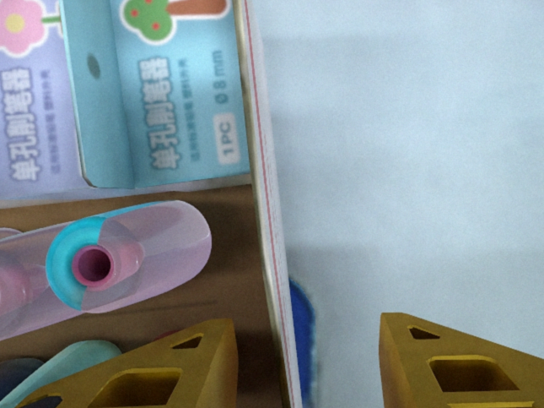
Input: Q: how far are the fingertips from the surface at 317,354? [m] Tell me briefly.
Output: The fingertips are 0.091m from the surface at 317,354.
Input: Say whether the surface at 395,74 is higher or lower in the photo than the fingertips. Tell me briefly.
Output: In the photo, the surface at 395,74 appears higher than the fingertips.
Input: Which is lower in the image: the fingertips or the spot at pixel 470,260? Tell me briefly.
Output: The fingertips are lower in the image.
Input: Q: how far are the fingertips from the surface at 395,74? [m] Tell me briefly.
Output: The fingertips are 0.119m from the surface at 395,74.
